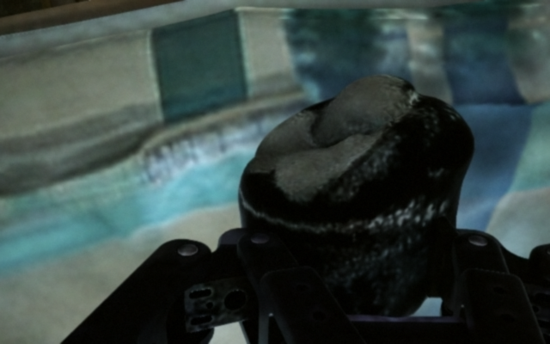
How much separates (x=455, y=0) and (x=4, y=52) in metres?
0.22

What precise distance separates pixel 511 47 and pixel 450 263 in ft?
0.41

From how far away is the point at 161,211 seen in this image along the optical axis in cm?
23.1

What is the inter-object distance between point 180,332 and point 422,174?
0.253 ft

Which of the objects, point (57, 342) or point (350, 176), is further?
point (57, 342)

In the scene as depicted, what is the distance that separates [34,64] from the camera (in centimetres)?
22.0

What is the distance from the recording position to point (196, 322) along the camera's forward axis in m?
0.12

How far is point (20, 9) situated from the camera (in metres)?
1.23

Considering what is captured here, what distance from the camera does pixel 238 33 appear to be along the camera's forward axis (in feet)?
0.67

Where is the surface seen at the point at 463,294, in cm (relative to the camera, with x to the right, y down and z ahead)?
(4.1, 2.7, 10.1)

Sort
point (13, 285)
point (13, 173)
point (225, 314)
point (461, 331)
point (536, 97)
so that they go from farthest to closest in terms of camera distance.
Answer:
point (13, 285)
point (13, 173)
point (536, 97)
point (225, 314)
point (461, 331)

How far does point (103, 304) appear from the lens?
96mm

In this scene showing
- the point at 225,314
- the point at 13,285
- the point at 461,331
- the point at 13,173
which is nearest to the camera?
the point at 461,331

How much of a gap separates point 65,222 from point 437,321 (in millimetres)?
197

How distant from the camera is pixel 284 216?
0.12 metres

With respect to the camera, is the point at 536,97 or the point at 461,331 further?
the point at 536,97

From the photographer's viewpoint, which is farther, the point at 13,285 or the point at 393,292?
the point at 13,285

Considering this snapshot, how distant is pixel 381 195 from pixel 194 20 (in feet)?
0.45

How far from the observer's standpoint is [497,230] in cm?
22.6

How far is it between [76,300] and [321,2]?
0.20 m

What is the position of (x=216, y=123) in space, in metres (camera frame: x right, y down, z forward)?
(-0.026, -0.022, 0.208)

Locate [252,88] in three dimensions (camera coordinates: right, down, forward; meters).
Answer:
(-0.010, -0.037, 0.204)

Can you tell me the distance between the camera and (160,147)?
21.4cm
